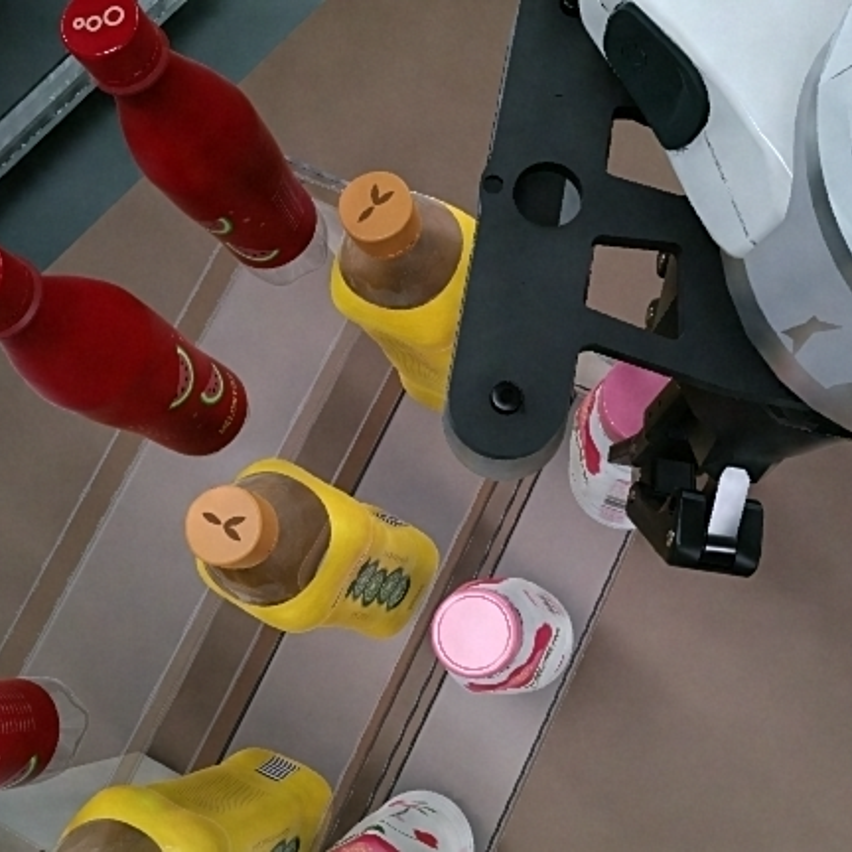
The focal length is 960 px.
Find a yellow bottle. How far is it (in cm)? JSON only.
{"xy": [387, 561], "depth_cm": 44.8}
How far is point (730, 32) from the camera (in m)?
0.178
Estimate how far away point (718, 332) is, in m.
0.211
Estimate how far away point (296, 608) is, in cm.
37.2
